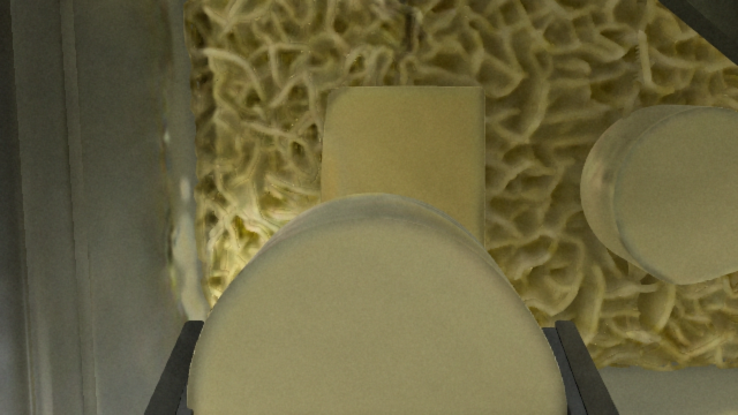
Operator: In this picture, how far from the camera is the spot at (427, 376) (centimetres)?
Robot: 12.8 centimetres
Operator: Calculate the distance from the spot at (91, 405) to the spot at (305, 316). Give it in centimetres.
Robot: 11.3 centimetres
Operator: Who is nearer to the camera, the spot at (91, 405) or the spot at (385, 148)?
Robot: the spot at (91, 405)
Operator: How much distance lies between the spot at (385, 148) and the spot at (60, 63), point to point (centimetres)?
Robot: 12.4 centimetres
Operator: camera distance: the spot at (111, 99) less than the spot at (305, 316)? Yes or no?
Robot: no
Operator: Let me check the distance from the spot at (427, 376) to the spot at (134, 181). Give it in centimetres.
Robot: 15.1 centimetres
